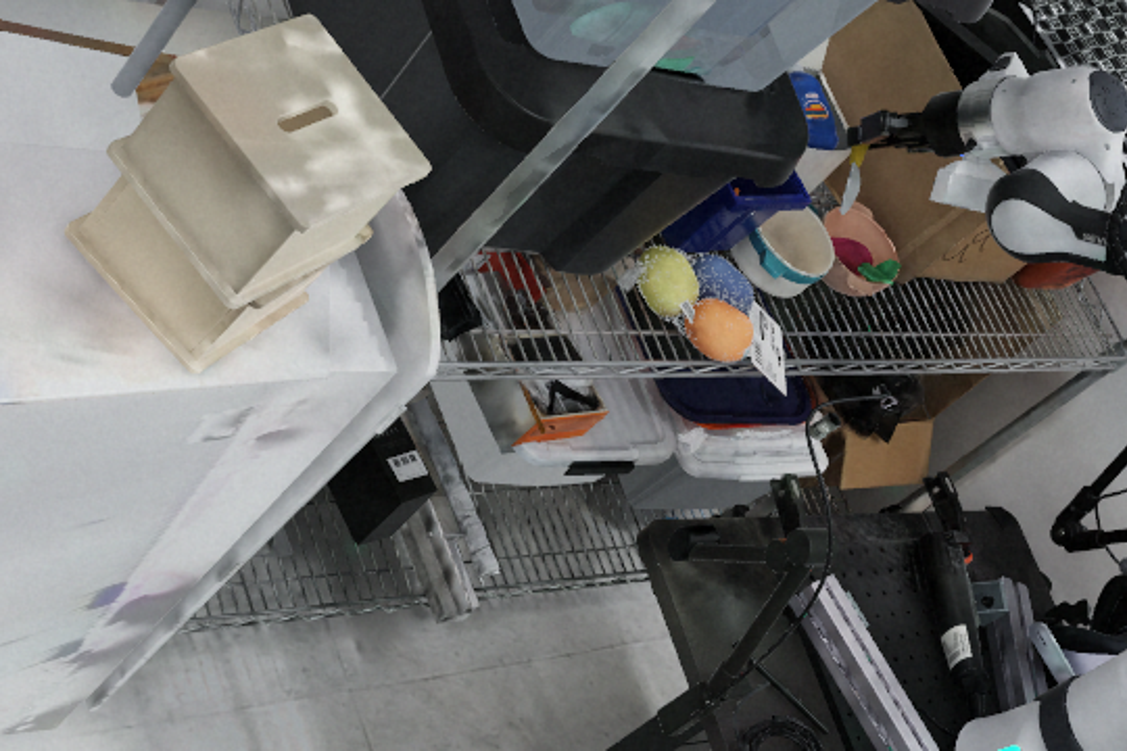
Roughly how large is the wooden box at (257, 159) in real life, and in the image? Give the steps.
True size ≈ 20.1 cm
Opposite edges: (167, 230), (362, 77)
Size in pixels = √((362 − 167)² + (230 − 77)²) = 248 px
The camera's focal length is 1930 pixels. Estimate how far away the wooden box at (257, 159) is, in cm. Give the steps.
Distance = focal length × true size ÷ size in pixels = 1930 × 20.1 ÷ 248 = 156.4 cm
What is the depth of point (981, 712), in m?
2.039
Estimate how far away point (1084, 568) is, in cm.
294.8
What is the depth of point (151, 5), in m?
3.028
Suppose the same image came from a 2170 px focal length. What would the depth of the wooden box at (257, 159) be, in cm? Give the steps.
Distance = focal length × true size ÷ size in pixels = 2170 × 20.1 ÷ 248 = 175.9 cm
